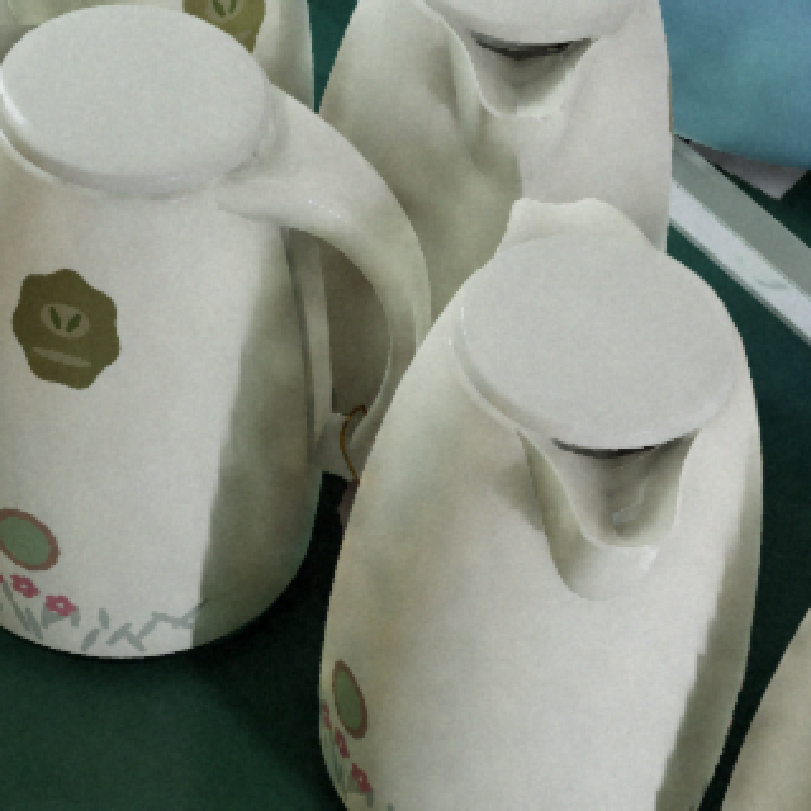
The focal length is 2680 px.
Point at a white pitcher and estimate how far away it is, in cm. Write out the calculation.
Location: (518, 688)
Endpoints: (345, 532), (755, 593)
Apparent size = sqrt((755 - 345)^2 + (593 - 532)^2) = 415 px
Physical size ≈ 13.1 cm
Distance from the camera = focal length * physical size / apparent size = 2680 * 13.1 / 415 = 84.6 cm
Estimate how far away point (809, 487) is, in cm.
105.9
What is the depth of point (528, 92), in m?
0.900
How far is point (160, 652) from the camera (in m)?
0.943
